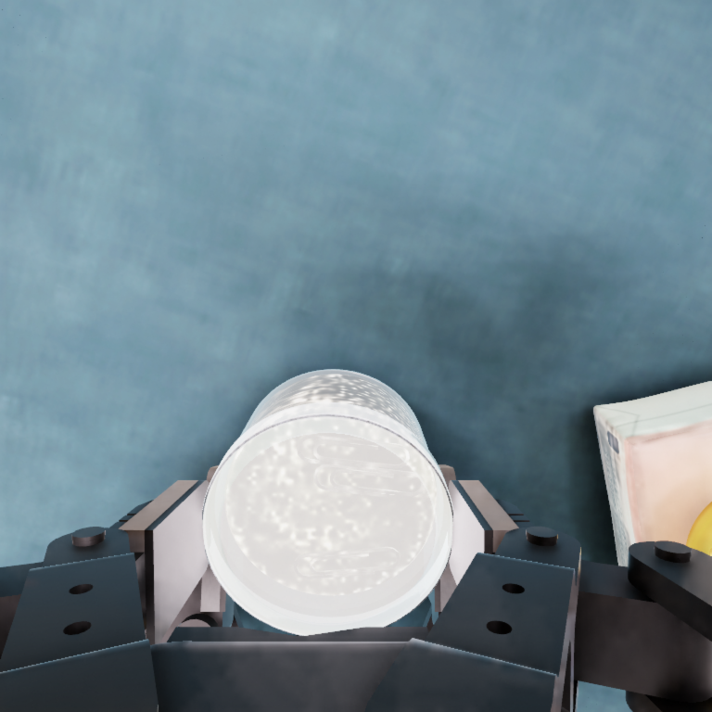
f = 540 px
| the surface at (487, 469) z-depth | 6.7 in. |
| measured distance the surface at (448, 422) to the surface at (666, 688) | 3.7 in. |
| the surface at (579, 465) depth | 6.7 in. |
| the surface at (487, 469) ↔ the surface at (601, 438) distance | 1.4 in. |
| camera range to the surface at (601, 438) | 6.4 in. |
